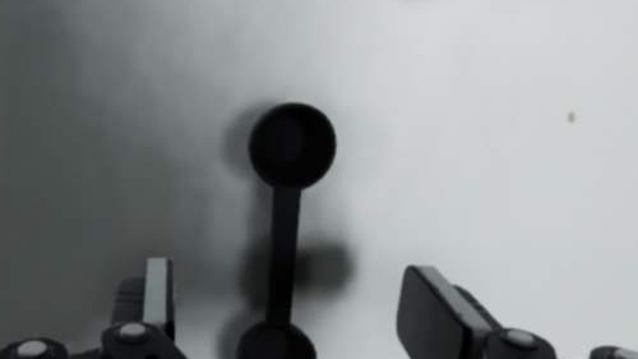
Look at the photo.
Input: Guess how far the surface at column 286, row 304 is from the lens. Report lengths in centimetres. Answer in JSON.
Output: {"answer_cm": 17.3}
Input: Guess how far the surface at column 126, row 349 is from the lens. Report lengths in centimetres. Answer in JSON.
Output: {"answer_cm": 10.4}
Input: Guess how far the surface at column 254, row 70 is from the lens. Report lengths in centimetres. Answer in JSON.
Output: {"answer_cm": 16.6}
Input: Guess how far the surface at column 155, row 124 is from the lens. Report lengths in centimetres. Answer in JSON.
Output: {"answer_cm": 16.0}
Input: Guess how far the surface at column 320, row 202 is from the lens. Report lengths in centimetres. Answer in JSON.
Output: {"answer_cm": 18.2}
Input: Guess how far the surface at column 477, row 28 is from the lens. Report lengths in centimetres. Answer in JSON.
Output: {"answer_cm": 18.6}
